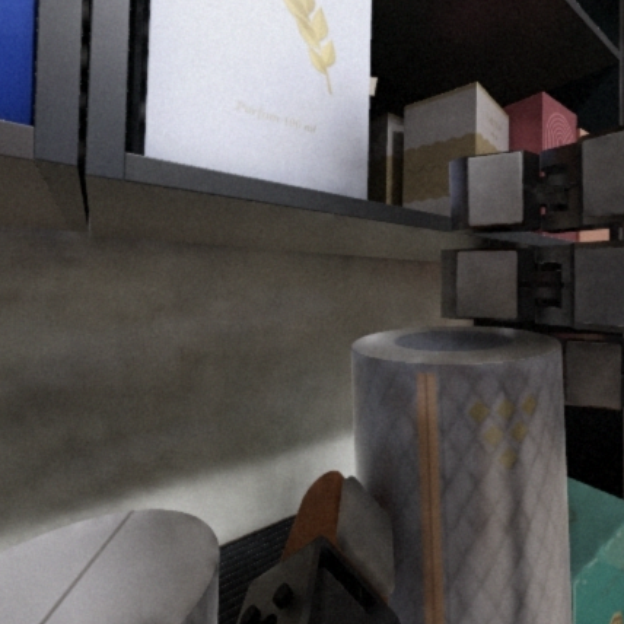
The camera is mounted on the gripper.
Please report the distance between the lens and the point at (318, 465). Answer in centimeters. Roughly is fine.
I'd estimate 52 centimeters.
Is the gap between the camera and the white box at (273, 110) smaller than 10 centimeters? Answer yes or no.
No
Tell me by how much the point at (547, 137) is farther from the camera than the point at (187, 566). Answer in centimeters. Roughly is fine.
The point at (547, 137) sits 18 centimeters further back.
Does the camera see the point at (79, 12) at a greater distance than the point at (306, 589)? Answer yes or no.
Yes
